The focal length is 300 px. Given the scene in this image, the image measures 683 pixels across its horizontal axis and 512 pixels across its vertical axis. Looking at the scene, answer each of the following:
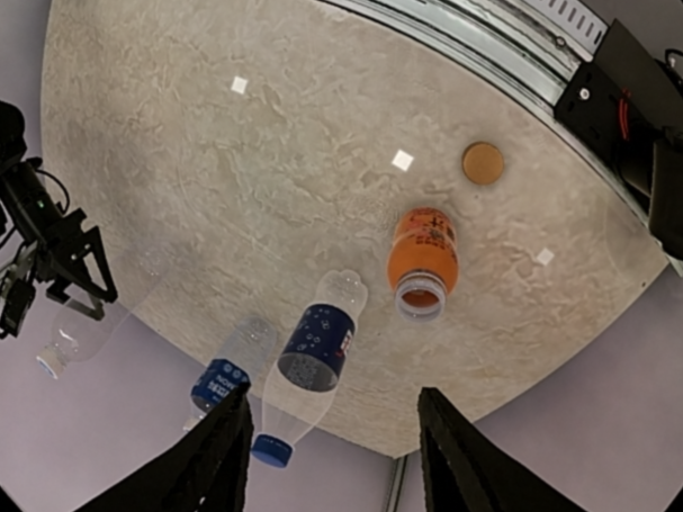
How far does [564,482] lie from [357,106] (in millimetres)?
540

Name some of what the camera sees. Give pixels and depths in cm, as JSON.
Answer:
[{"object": "clear bottle", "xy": [72, 324], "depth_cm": 20.3}, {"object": "orange bottle", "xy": [419, 235], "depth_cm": 23.7}]

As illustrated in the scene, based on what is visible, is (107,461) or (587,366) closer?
(587,366)

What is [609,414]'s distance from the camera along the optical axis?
257 mm

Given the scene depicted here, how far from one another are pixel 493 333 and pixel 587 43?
35.4cm

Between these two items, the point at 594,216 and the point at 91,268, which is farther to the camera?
the point at 91,268

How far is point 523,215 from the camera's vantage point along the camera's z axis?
26.9 cm

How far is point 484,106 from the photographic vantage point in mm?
229

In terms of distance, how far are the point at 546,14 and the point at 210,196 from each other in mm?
426

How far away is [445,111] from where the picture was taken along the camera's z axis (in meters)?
0.24

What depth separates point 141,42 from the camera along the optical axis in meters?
0.27

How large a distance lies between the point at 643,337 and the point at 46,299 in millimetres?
1227

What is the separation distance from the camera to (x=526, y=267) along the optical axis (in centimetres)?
29.7

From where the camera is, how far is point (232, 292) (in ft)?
1.46

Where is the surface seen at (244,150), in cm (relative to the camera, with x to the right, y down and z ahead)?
(-10.9, -11.9, 31.6)

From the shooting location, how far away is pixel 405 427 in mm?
529

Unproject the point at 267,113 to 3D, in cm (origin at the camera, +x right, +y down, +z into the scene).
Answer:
(-7.8, -14.9, 28.7)

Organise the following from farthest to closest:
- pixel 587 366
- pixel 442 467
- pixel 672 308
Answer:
pixel 587 366 > pixel 672 308 > pixel 442 467
